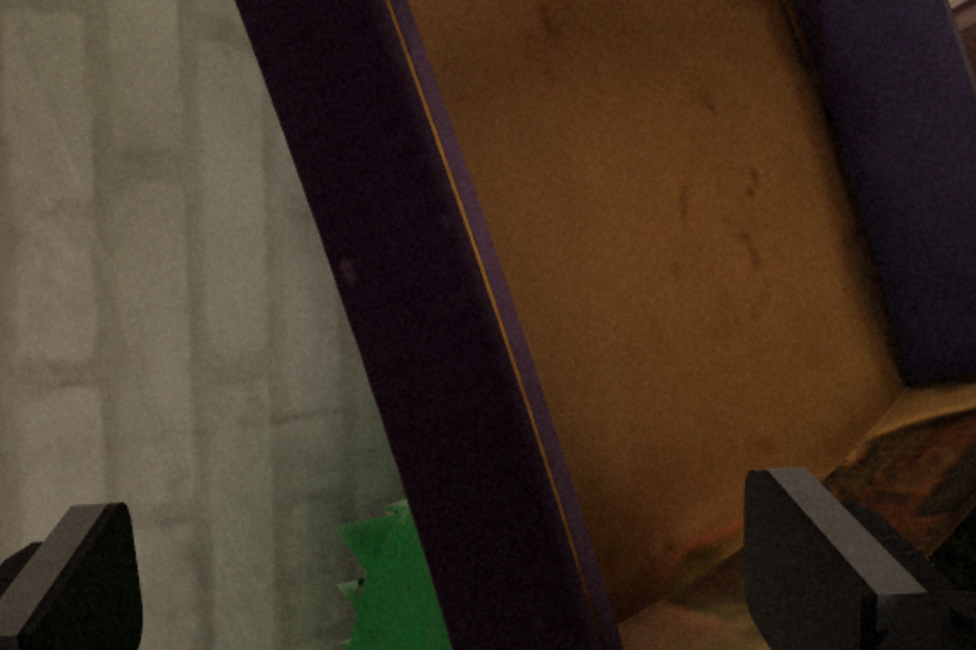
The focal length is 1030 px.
### Find the gripper displacement, left-right and up-down in the camera view, that aligns it with the surface at 545,189. [m] Use signs: + is right and up.
+0.034, +0.033

### Find the depth of the surface at 545,189. [m]
0.288

